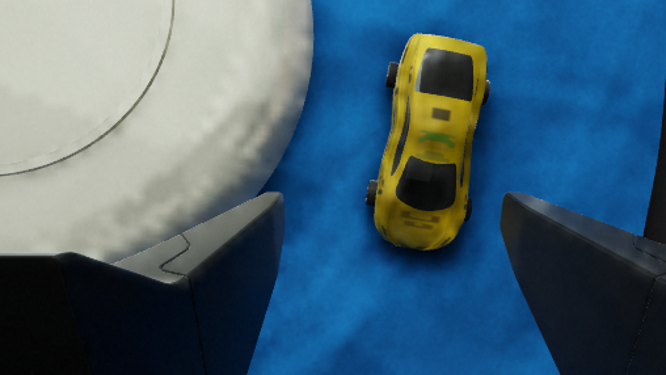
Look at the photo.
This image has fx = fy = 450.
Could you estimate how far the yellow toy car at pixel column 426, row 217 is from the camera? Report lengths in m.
0.155 metres
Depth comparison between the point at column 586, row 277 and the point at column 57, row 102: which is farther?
the point at column 57, row 102
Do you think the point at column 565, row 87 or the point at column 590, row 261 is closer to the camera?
the point at column 590, row 261
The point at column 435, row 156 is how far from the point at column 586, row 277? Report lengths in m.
0.080 metres
